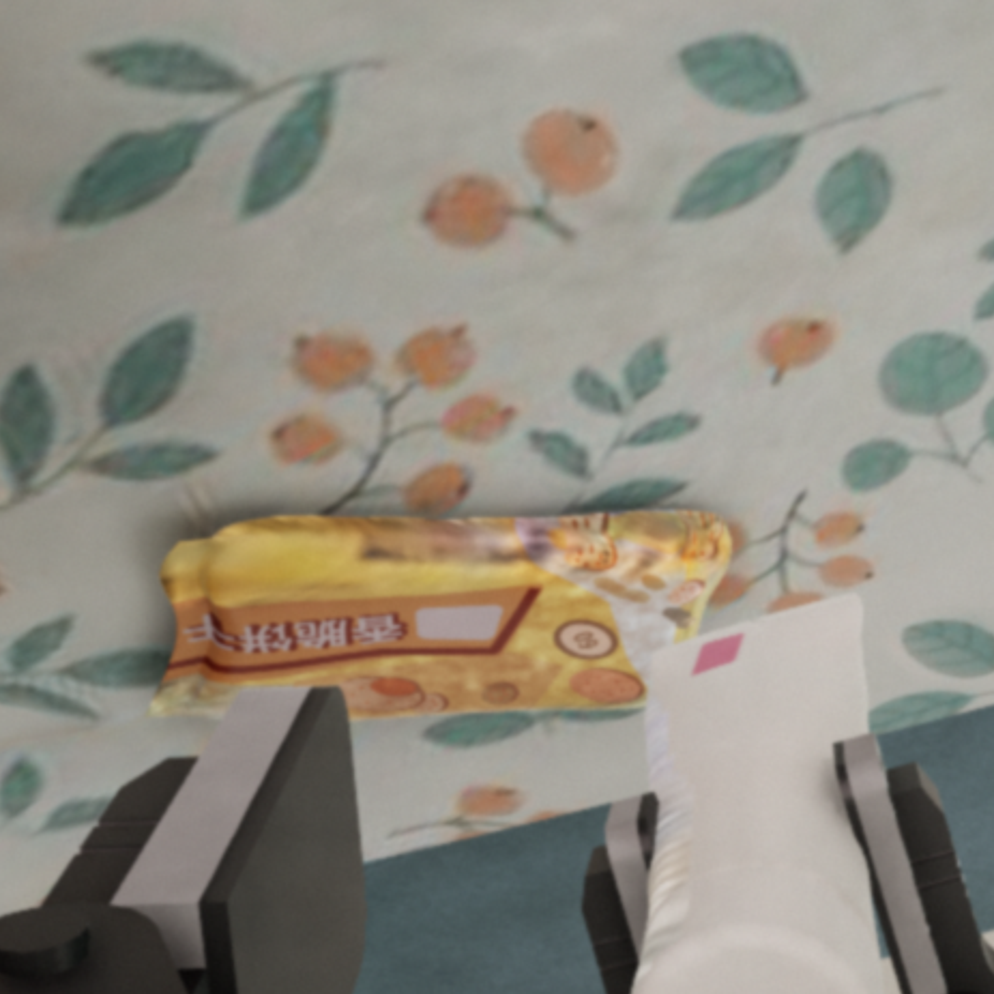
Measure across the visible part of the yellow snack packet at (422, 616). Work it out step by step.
Actual size ≈ 15.1 cm
Opposite edges: (176, 620), (701, 613)
Apparent size = √((701 − 176)² + (620 − 613)²) = 525 px
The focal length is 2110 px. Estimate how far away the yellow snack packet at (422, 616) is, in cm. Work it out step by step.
Distance from the camera = focal length × actual size / apparent size = 2110 × 15.1 / 525 = 60.7 cm
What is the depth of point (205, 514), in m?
0.580
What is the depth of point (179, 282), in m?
0.511
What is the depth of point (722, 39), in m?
0.481
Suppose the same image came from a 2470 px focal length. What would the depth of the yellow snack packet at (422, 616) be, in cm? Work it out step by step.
Distance from the camera = focal length × actual size / apparent size = 2470 × 15.1 / 525 = 71.0 cm
